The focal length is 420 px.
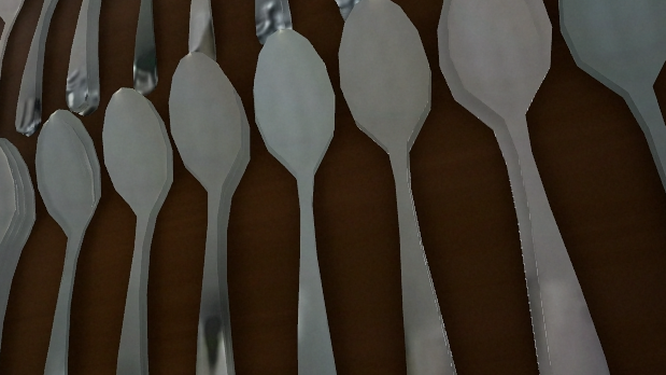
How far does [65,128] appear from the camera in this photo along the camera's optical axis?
0.845ft

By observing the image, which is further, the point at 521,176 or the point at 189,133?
the point at 189,133

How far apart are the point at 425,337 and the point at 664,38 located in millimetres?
157

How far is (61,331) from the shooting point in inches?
8.92

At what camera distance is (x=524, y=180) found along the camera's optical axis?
17.2 cm

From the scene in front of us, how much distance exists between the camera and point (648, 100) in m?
0.167

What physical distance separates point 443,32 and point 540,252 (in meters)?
0.107

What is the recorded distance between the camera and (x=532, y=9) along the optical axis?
7.28 inches

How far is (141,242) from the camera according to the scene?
0.229 metres

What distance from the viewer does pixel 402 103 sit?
20.5cm

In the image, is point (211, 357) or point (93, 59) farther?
point (93, 59)

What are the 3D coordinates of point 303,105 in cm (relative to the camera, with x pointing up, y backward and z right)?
(4.3, -22.1, -1.5)

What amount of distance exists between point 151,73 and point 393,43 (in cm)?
16.5

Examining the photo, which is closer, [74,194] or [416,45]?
[416,45]

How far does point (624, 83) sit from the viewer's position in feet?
0.568

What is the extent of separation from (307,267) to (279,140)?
0.229ft

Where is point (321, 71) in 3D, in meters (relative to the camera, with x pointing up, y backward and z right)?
(0.058, -0.211, -0.006)

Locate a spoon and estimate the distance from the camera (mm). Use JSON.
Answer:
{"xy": [284, 60], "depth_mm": 219}
